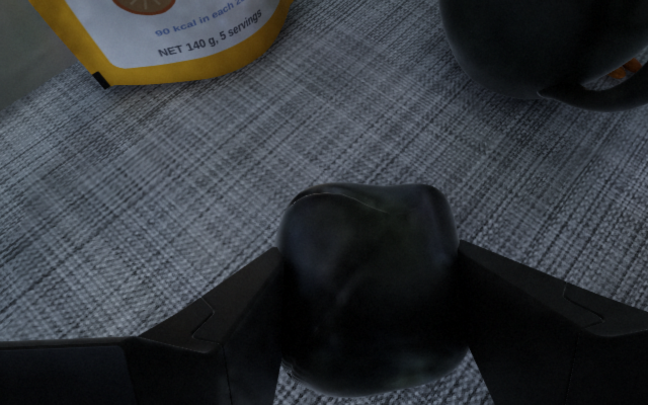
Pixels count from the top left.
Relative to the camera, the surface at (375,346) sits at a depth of 9 centimeters.
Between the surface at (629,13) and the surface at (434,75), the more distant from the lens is the surface at (434,75).
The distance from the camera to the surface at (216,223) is 20 centimeters.
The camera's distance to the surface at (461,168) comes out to 21 centimeters.
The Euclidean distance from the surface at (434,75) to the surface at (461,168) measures 6 centimeters.
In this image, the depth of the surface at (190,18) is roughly 21 centimeters.
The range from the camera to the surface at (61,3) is 18 centimeters.
